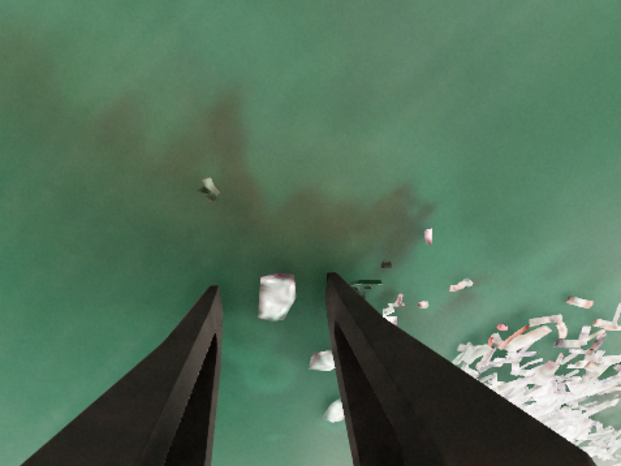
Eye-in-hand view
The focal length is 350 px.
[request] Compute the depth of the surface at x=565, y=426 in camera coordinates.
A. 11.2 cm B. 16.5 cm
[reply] B.
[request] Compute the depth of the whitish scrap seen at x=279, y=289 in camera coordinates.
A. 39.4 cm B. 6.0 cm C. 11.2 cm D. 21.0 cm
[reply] C.
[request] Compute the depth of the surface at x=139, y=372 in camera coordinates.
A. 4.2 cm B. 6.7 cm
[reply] B.
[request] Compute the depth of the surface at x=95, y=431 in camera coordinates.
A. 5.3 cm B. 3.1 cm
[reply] A.
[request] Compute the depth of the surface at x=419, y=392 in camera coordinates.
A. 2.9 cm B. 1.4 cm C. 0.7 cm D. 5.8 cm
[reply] D.
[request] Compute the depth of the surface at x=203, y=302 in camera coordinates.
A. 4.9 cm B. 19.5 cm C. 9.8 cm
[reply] C.
